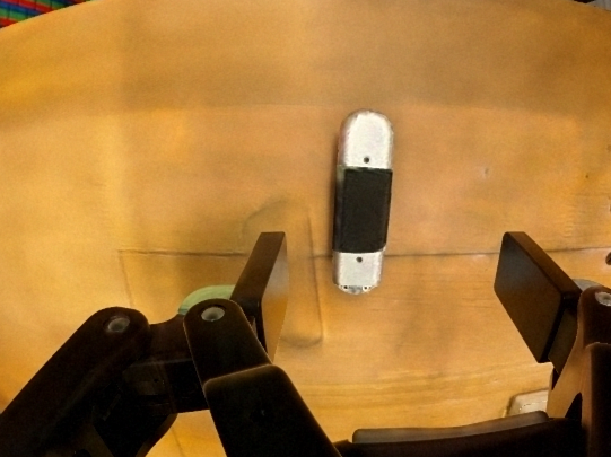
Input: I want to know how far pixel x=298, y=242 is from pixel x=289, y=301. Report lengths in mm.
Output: 35
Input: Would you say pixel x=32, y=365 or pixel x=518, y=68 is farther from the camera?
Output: pixel x=32, y=365
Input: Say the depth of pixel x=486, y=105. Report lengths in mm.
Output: 166
